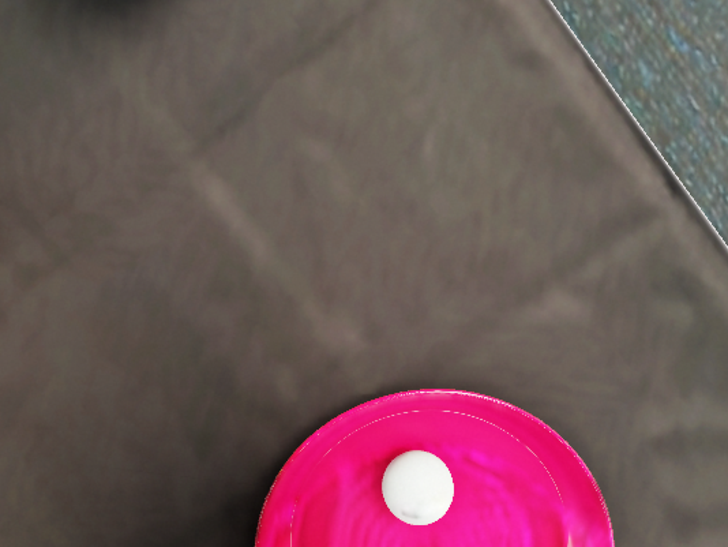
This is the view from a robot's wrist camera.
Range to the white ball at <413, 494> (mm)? The white ball at <413, 494> sits about 217 millimetres away.
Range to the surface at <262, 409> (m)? It's roughly 0.255 metres from the lens.
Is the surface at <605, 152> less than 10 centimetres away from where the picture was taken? no
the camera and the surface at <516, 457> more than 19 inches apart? no
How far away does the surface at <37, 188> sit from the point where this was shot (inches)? It's about 10.0 inches away.
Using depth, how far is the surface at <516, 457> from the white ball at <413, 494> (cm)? Roughly 6.9 centimetres in a straight line.
